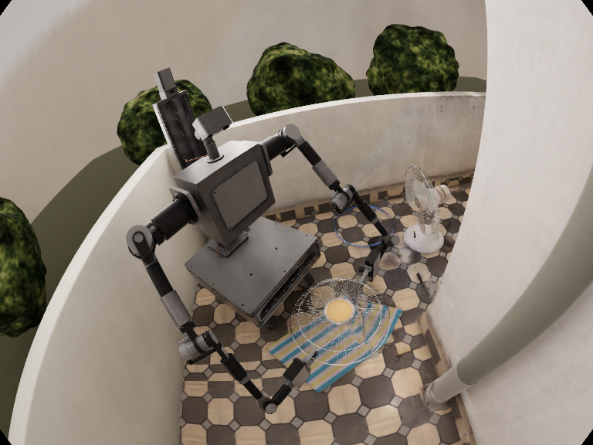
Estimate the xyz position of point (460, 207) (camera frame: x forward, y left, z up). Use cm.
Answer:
(169.6, -131.5, 12.1)

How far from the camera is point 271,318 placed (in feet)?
3.85

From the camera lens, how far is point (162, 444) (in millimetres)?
688

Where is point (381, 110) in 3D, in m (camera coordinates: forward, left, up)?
(1.482, -0.564, 0.750)

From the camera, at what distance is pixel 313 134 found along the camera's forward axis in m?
1.56

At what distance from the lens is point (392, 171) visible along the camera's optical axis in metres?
1.79

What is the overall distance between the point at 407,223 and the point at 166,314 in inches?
65.81

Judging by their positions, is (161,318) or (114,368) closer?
(114,368)

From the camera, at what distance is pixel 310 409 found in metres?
0.91

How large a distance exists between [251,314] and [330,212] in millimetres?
1174

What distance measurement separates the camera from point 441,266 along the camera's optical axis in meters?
1.35

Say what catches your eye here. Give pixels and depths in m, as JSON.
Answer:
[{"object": "white wire fan cage", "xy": [335, 311], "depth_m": 0.987}]

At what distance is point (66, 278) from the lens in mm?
632

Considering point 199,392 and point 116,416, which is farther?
point 199,392

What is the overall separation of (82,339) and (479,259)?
1.32 m

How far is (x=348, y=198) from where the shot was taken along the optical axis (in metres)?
1.15

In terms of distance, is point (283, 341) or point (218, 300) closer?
point (283, 341)

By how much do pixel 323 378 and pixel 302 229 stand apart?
108.4 centimetres
